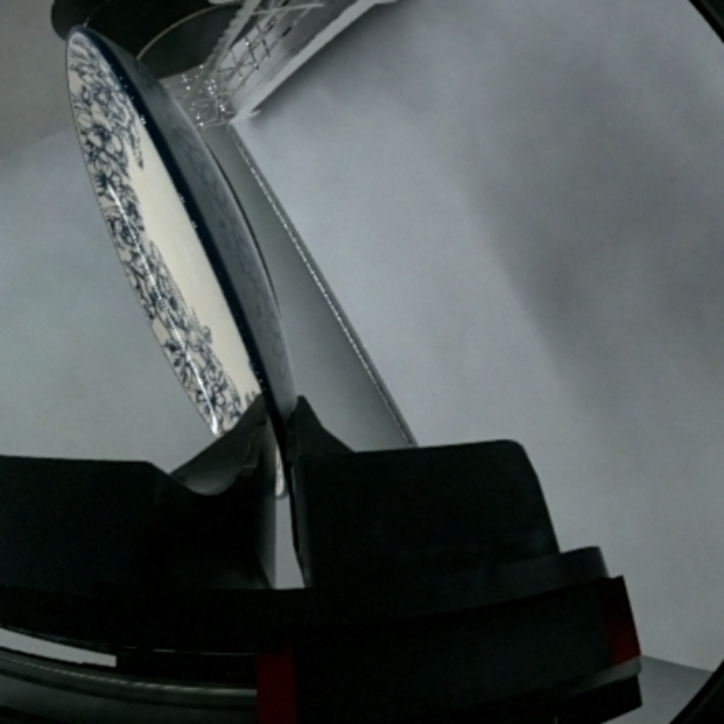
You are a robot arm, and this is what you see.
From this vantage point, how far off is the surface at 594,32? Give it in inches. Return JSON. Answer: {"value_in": 8.6}
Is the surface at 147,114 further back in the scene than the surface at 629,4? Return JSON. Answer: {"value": false}
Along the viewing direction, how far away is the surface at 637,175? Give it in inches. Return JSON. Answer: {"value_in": 10.0}
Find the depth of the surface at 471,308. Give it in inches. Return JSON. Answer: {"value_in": 18.2}
